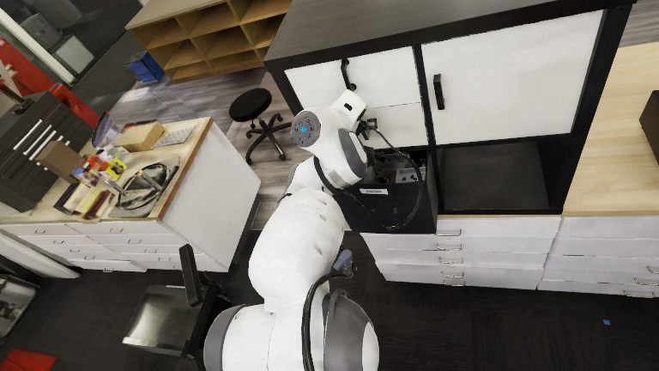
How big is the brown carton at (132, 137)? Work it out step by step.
Real size ~ 33.0 cm
Endpoints: (114, 140), (163, 133)
Size in pixels = sqrt((163 - 114)**2 + (140 - 133)**2) = 49 px
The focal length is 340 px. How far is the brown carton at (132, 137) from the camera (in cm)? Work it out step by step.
Depth = focal length * real size / size in pixels = 340 * 33.0 / 49 = 229.0 cm
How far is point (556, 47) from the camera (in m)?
0.70
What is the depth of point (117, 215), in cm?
197.1
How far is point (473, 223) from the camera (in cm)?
130.3
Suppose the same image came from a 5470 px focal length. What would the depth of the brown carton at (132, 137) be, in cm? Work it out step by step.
Depth = focal length * real size / size in pixels = 5470 * 33.0 / 49 = 3683.9 cm
